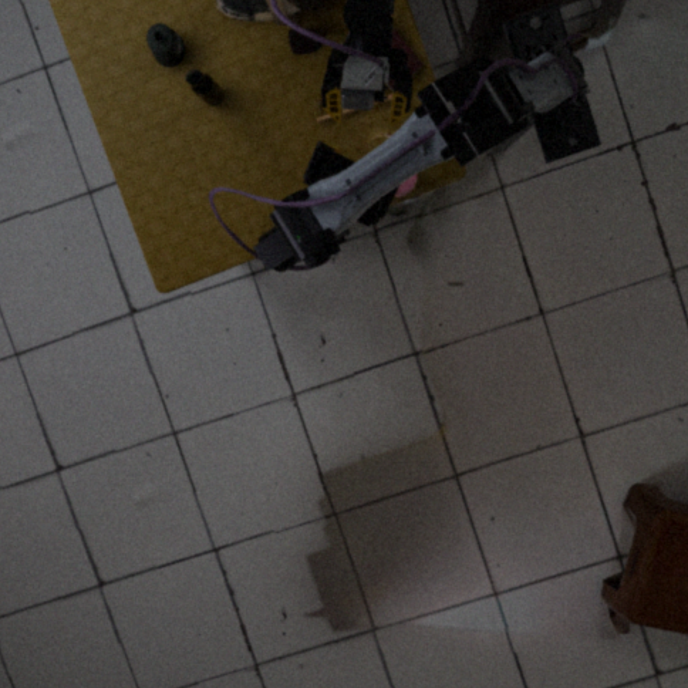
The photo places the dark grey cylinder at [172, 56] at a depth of 1.4 m.
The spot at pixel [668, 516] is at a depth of 2.1 m.
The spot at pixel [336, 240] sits 1.2 m from the camera.
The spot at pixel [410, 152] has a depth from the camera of 1.1 m.
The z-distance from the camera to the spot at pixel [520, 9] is 1.7 m.
